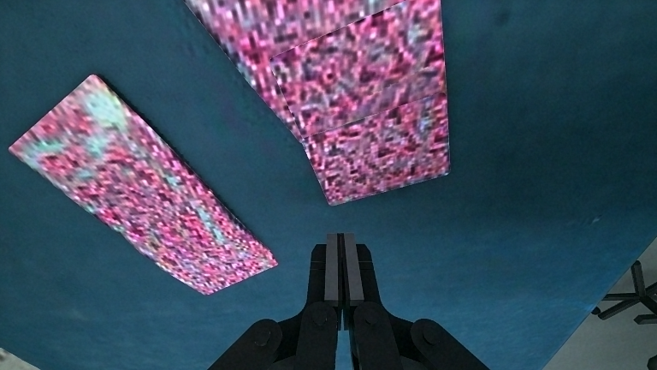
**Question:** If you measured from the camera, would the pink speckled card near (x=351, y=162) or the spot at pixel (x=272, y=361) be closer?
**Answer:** the spot at pixel (x=272, y=361)

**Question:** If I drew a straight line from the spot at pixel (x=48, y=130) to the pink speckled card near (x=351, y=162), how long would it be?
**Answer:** about 18.4 centimetres

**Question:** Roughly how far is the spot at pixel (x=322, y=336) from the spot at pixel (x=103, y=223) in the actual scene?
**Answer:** about 20.2 centimetres

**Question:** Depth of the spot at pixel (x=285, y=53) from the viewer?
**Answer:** about 12.1 centimetres

